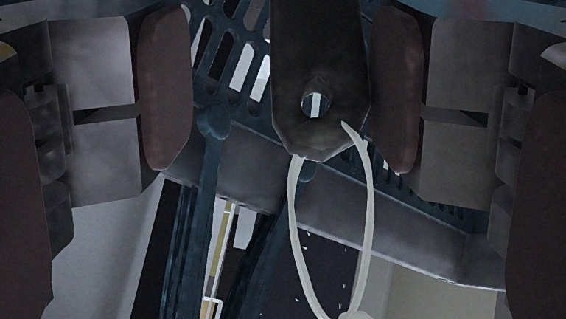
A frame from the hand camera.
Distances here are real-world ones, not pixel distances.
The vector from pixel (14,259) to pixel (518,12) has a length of 8.9cm.
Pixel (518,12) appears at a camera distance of 11.1cm.
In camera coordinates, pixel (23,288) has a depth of 7.4cm.
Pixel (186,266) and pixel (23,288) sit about 11.8cm from each other.
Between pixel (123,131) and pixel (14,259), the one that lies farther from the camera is pixel (123,131).
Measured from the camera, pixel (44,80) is 10.5cm away.
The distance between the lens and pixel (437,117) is 11.4cm.
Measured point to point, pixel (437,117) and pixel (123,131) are 5.6cm apart.
